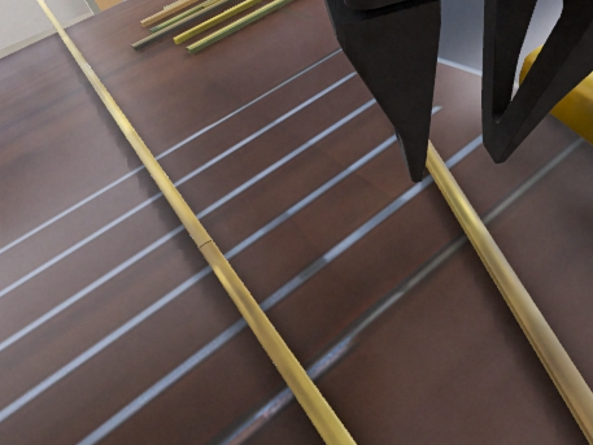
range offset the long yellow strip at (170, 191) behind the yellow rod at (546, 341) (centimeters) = 10
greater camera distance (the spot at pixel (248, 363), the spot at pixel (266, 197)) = spot at pixel (266, 197)
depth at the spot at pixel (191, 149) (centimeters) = 24
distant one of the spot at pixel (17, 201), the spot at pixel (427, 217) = spot at pixel (17, 201)
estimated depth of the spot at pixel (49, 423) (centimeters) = 14
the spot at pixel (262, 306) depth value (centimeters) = 15
